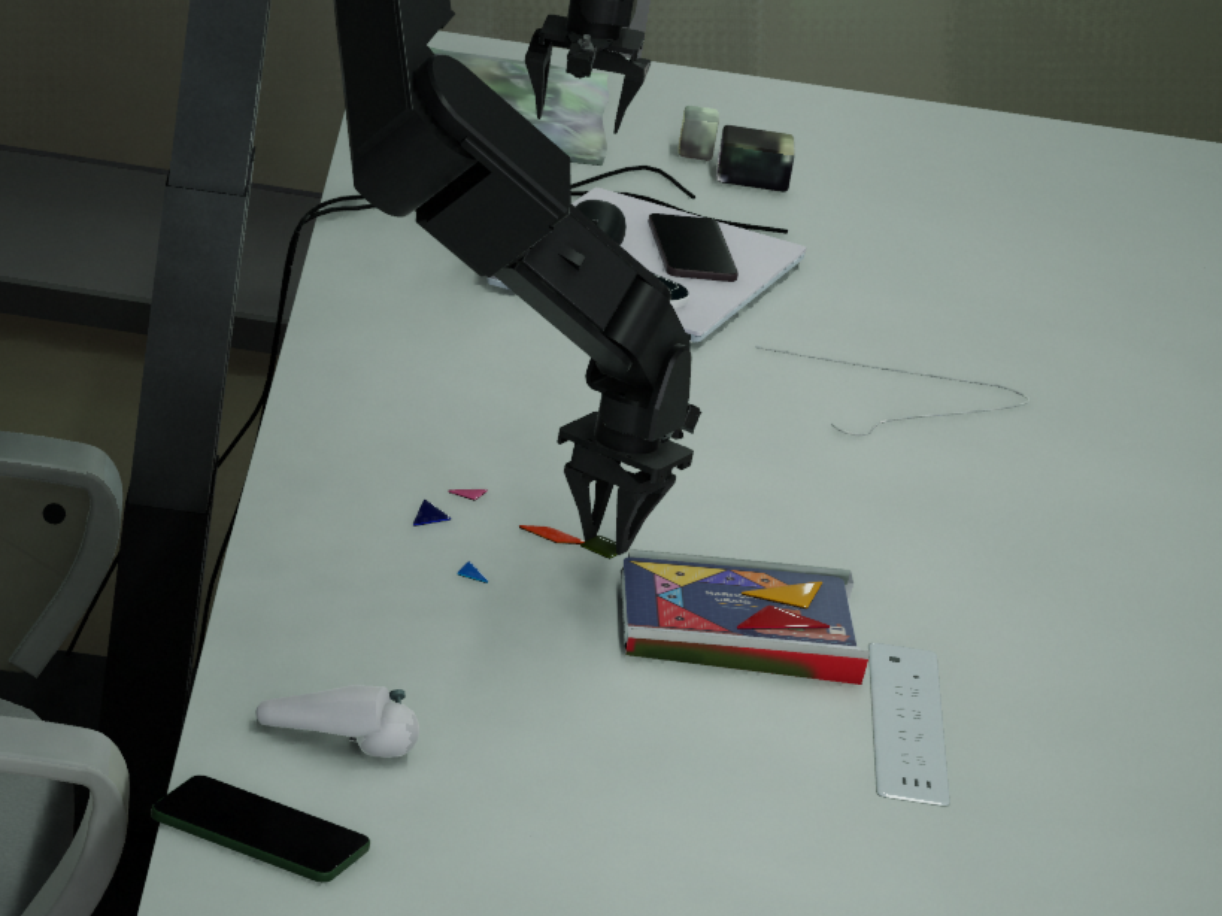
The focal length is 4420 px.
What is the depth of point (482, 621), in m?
3.747
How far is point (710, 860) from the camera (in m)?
3.414
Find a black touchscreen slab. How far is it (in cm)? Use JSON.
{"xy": [185, 812], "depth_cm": 334.9}
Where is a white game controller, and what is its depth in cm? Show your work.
Pixel: (373, 709)
Edges: (258, 706), (418, 726)
Apparent span = √((418 - 258)² + (726 - 706)²) = 161 px
Real span ≈ 13.0 cm
Depth = focal length × real span / apparent span = 4420 × 13.0 / 161 = 356.9 cm
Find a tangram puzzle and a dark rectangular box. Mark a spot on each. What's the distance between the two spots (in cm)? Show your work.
Tangram puzzle: at (687, 624), depth ≈ 374.6 cm
Dark rectangular box: at (736, 166), depth ≈ 482.7 cm
Offset across the image ≈ 47.7 cm
Depth offset = 482.7 - 374.6 = 108.1 cm
Distance = √(offset across the image² + depth offset²) = √(47.7² + 108.1²) = 118.2 cm
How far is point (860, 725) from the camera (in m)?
3.664
